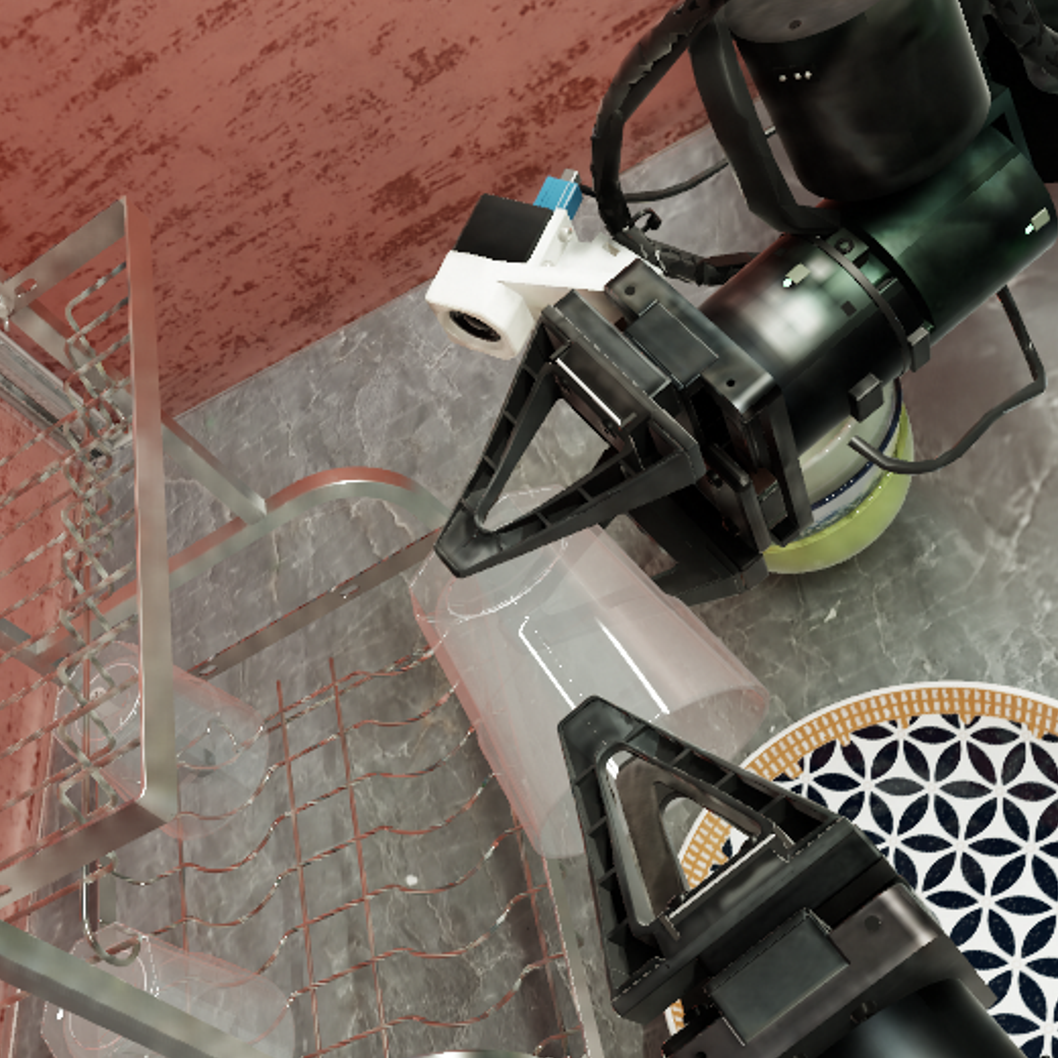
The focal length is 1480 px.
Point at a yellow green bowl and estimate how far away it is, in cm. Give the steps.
Position in the image: (808, 552)
Endpoints: (777, 573), (907, 490)
Size in the image = sqrt((907 - 777)^2 + (573 - 490)^2) = 154 px
Actual size ≈ 6.6 cm
Depth = focal length * actual size / size in the image = 1480 * 6.6 / 154 = 63.4 cm
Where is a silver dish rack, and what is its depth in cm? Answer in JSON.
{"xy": [41, 965], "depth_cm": 43.5}
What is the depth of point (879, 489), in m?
0.642
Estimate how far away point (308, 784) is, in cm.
84.2
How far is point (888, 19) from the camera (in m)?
0.384
